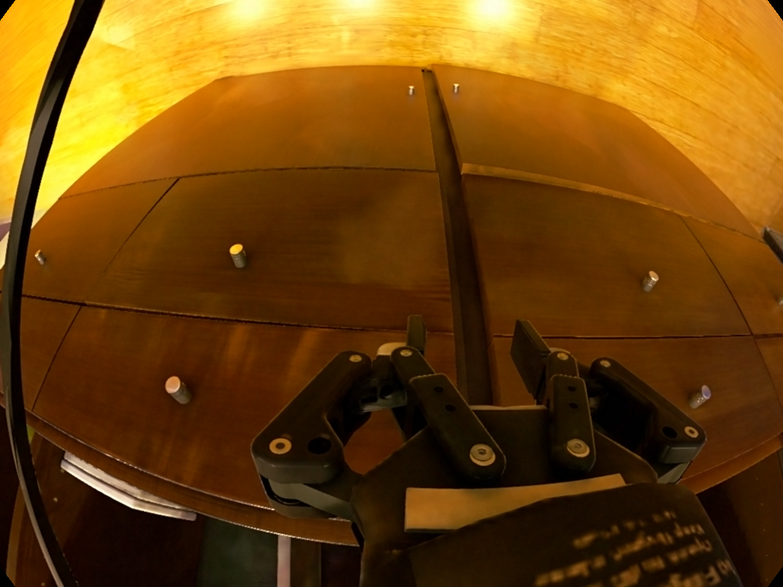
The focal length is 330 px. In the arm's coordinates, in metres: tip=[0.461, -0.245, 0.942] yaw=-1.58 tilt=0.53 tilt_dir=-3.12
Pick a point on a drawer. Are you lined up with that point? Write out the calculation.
Drawer: pixel (612, 261)
Going straight down, the gripper lands at: (421, 52)
Offset right in the image ≈ 0.172 m
Offset up in the image ≈ -0.048 m
Image right, in the arm's axes = (cos(yaw), sin(yaw)) = (cos(-1.58), sin(-1.58)) = (-0.009, -1.000)
Image up, in the arm's axes = (-sin(yaw), cos(yaw)) = (1.000, -0.009)
Move = offset right * image right + offset up * image up = 0.172 * (-0.009, -1.000) + (-0.048) * (1.000, -0.009) = (-0.050, -0.172) m
Goal = tip + move = (0.461, -0.245) + (-0.050, -0.172) = (0.411, -0.417) m
Length of the move = sqrt((-0.050)^2 + (-0.172)^2) = 0.179 m
Lined up (within 0.02 m)? 0.179 >= 0.02, so no
